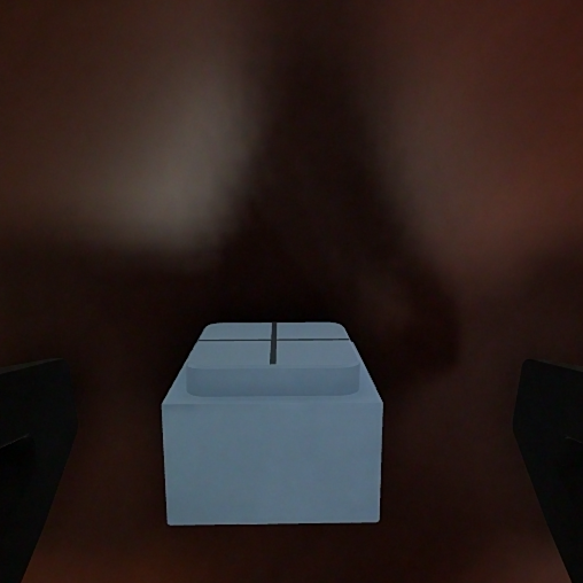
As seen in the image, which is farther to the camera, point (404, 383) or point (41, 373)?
point (404, 383)

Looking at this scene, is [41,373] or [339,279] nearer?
[41,373]

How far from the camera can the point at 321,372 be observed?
7.7 centimetres

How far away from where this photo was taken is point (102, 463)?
0.362 ft

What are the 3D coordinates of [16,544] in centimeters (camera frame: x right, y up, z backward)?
(-3.8, -3.5, -7.3)

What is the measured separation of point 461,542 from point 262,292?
0.233 ft

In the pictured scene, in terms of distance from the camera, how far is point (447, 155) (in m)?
0.100

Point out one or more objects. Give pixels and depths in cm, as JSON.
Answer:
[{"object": "light blue square brick", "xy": [274, 393], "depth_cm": 7.7}]

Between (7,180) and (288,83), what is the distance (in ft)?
0.184

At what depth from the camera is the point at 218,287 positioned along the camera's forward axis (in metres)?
0.104

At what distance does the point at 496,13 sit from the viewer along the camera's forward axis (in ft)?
0.314

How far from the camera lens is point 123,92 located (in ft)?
0.318

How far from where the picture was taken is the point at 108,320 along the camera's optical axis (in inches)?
4.12

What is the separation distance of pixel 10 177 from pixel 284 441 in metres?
0.072

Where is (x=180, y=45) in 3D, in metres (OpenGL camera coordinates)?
(-0.020, 0.045, -0.096)

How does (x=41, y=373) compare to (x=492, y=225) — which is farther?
(x=492, y=225)

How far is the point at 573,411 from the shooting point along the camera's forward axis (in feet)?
0.241
